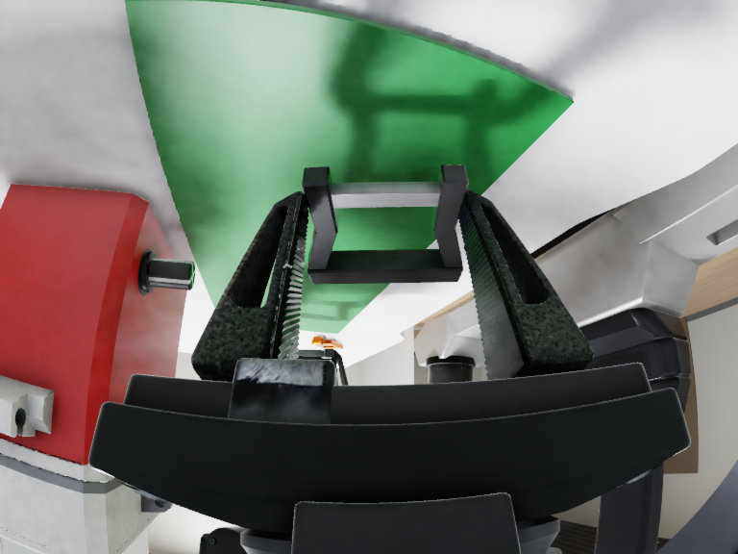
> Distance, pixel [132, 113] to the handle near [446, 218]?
Just about 131 mm.
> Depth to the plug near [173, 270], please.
It's 185 mm away.
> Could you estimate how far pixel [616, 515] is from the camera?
Approximately 275 mm.
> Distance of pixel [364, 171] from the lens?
Estimated at 154 mm.
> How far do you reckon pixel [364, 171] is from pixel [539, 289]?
I get 94 mm.
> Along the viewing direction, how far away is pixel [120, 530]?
The camera is 129 mm from pixel [120, 530].
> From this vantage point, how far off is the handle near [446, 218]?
123 mm from the camera.
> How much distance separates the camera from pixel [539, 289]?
It's about 88 mm away.
